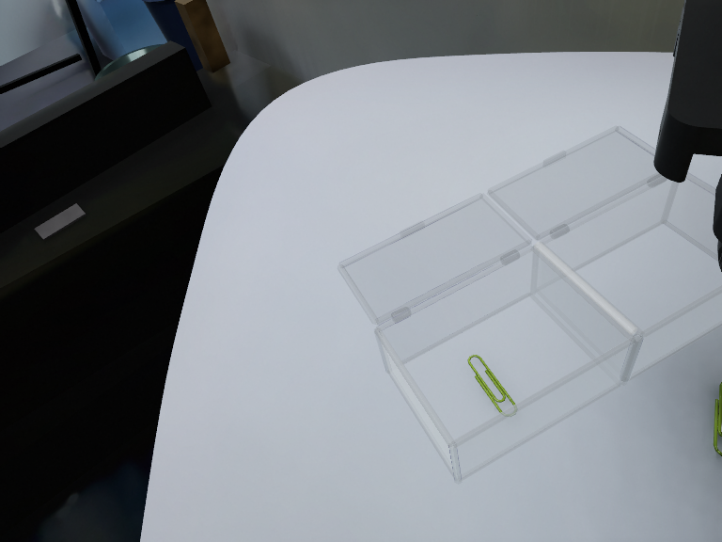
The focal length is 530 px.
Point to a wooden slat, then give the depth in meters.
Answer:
[208,39], 1.191 meters

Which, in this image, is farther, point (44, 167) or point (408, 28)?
point (44, 167)

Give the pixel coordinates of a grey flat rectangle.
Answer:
[53, 229]

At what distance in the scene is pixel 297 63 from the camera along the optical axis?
1.100 m

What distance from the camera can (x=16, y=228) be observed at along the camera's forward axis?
0.972 m

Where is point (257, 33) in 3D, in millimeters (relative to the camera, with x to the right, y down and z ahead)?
(-226, -516, 1162)

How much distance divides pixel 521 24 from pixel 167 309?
0.843 metres

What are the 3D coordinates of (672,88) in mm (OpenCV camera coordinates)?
(59, -35, 102)

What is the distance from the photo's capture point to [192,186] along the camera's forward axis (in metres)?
0.965

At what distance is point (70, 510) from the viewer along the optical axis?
3.463 feet

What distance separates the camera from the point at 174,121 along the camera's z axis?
3.578ft

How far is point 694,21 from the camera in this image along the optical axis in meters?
0.115

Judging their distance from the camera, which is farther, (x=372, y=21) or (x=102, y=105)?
(x=102, y=105)

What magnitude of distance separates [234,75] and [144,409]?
754 mm

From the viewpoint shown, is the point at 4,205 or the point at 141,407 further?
the point at 141,407

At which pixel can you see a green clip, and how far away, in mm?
[496,381], 227 mm

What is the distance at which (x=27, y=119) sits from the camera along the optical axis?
959mm

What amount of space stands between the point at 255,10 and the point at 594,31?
82.8cm

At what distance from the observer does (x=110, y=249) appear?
941 millimetres

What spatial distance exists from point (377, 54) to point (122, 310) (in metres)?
0.663
